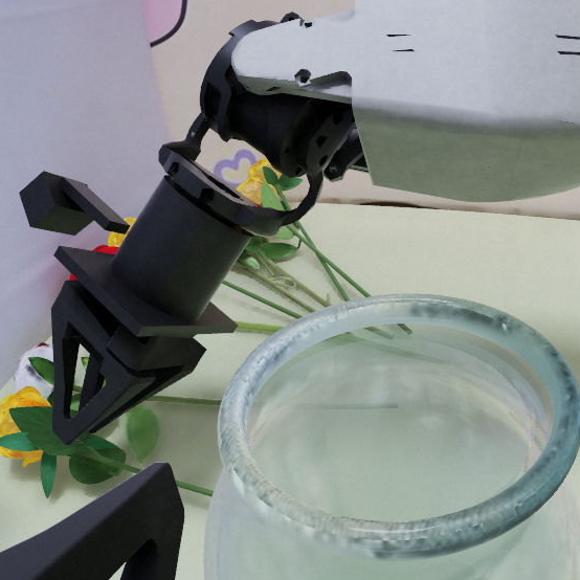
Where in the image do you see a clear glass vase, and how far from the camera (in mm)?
(446, 526), 96 mm

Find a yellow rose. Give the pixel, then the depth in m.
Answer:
(23, 428), 0.355 m

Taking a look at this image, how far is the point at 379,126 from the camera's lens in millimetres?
264

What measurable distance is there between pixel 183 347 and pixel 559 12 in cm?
25.3

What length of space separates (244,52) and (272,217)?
8.1 cm

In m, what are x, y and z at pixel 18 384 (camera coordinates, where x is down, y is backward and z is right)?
(0.064, -0.425, -0.197)

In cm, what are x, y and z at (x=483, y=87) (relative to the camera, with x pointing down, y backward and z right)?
(-8.6, -24.7, 7.8)

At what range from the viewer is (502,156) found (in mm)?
265

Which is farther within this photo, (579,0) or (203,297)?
(203,297)

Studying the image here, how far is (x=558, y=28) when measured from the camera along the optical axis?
247 mm

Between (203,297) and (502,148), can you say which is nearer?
(502,148)

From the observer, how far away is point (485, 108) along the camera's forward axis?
0.245 metres

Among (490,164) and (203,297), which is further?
(203,297)

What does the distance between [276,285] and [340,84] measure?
0.291 metres

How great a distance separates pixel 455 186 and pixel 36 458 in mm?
308

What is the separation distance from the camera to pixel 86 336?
1.022 ft

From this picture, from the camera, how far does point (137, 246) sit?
311 mm

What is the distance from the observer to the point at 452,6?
25.9 centimetres

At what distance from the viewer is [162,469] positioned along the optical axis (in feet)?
0.364
